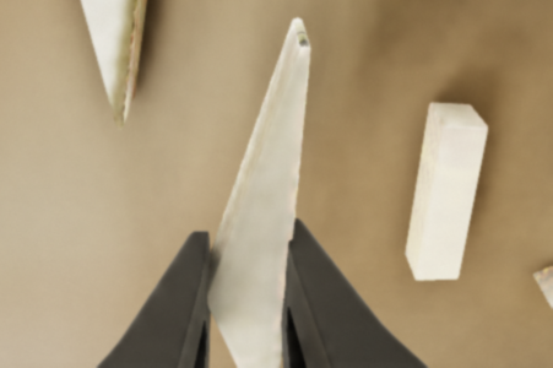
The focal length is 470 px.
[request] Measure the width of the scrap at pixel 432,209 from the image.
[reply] Probably around 0.013 m.
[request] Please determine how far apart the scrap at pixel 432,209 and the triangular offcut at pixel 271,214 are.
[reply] 0.052 m
